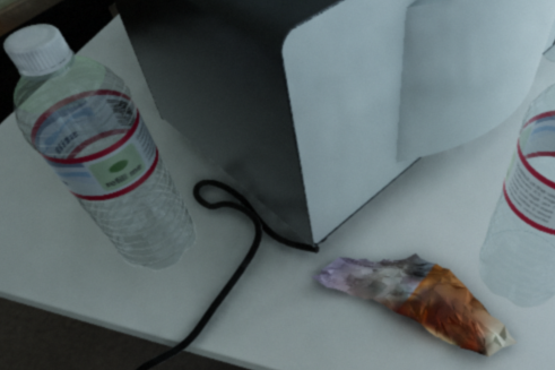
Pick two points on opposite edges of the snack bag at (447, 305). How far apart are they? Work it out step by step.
Actual size ≈ 13.1 cm
Edges: (345, 258), (509, 333)
Apparent size = √((509 − 345)² + (333 − 258)²) = 180 px
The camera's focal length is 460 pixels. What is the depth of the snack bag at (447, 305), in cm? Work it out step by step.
Depth = focal length × actual size ÷ apparent size = 460 × 13.1 ÷ 180 = 33.5 cm
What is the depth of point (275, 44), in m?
0.219
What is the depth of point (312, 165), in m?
0.291
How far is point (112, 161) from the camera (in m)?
0.279
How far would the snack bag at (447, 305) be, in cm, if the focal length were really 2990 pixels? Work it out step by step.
Depth = focal length × actual size ÷ apparent size = 2990 × 13.1 ÷ 180 = 217.6 cm
